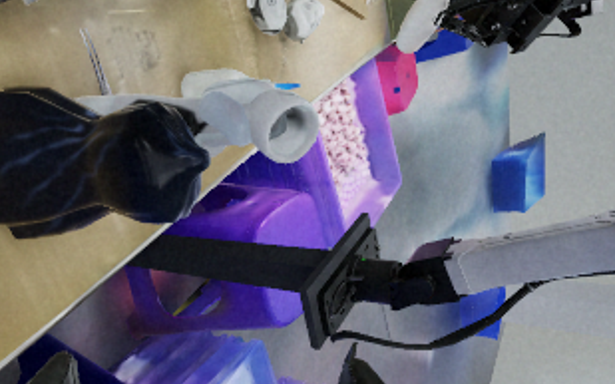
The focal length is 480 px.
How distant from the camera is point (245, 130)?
24.0cm

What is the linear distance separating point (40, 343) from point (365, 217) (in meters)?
0.575

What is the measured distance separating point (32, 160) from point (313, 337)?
0.472 meters

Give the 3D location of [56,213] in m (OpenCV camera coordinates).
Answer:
(-0.148, 0.013, 0.259)

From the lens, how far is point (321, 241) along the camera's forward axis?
4.194 ft

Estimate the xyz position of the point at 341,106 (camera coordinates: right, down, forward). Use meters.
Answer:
(0.082, -0.260, 1.527)

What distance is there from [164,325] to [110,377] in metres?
0.550

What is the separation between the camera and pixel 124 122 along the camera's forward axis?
0.221m

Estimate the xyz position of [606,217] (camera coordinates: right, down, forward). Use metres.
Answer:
(0.297, 0.029, 0.560)

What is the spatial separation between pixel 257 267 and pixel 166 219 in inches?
20.77

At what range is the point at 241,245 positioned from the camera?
2.635 feet

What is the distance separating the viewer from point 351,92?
158.8 cm

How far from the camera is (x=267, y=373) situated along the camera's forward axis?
4.102 ft

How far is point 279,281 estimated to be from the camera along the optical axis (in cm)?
74.6

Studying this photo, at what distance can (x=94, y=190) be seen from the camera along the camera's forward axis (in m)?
0.242

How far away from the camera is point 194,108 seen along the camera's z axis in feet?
0.830
